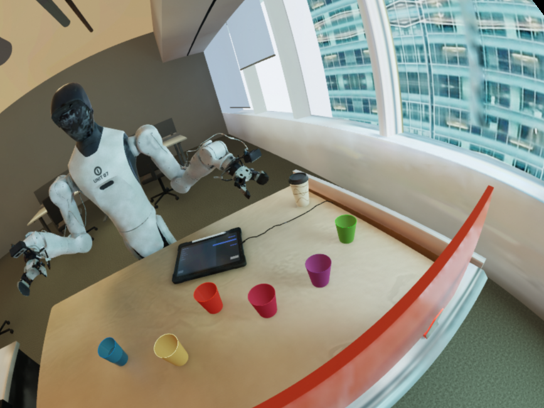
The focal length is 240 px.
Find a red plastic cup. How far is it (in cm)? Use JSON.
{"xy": [206, 292], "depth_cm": 74.0}
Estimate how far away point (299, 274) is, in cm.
77.4
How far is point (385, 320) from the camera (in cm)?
18.5
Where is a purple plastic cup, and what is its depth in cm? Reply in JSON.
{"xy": [315, 270], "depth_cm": 74.2}
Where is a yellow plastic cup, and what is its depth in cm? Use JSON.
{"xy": [169, 349], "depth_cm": 59.3}
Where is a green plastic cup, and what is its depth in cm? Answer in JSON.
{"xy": [348, 229], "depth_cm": 78.5}
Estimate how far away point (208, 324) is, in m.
0.681
